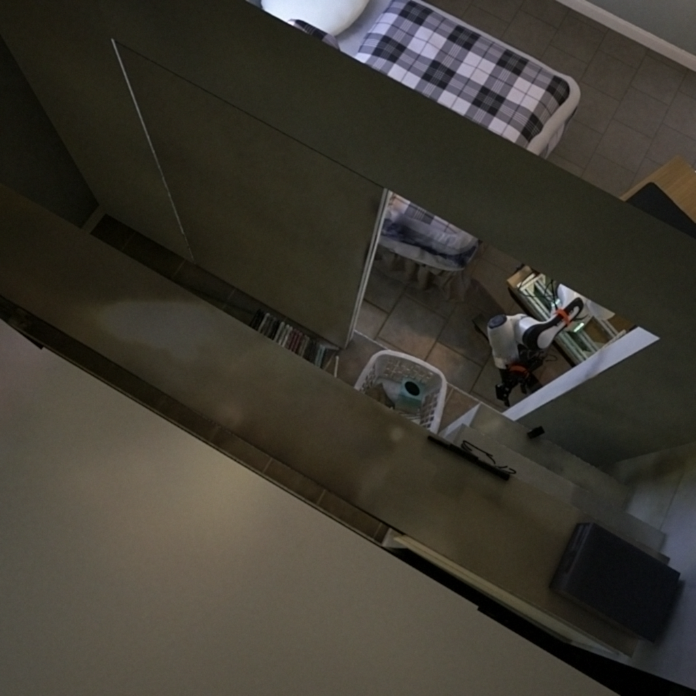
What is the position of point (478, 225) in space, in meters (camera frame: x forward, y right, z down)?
(1.774, 0.351, -0.329)

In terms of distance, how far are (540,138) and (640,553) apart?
98.57 inches

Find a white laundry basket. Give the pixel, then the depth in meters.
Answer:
[381, 361], 3.221 meters

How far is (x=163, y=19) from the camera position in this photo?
1711 millimetres

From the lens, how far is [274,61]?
162.1cm

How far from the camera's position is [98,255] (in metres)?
2.108

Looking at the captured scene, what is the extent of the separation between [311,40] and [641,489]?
6.249ft

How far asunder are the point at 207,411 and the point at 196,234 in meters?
1.304

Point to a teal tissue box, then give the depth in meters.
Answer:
[405, 402], 3.220 meters

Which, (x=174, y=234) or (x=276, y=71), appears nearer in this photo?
(x=276, y=71)

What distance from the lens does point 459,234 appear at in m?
3.430

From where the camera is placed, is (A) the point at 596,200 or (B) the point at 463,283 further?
(B) the point at 463,283

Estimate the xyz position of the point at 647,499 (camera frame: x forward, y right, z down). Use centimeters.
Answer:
(232.2, 105.1, 53.1)

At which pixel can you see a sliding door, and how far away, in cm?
(289, 249), 262.2 cm

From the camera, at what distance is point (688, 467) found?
216.5 cm

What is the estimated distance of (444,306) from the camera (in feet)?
12.914

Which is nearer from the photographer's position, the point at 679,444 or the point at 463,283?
the point at 679,444

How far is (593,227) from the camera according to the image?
1.534 metres

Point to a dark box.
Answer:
(559, 582)

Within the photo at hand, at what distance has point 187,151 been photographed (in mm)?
2322

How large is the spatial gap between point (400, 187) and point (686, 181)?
90.39 inches
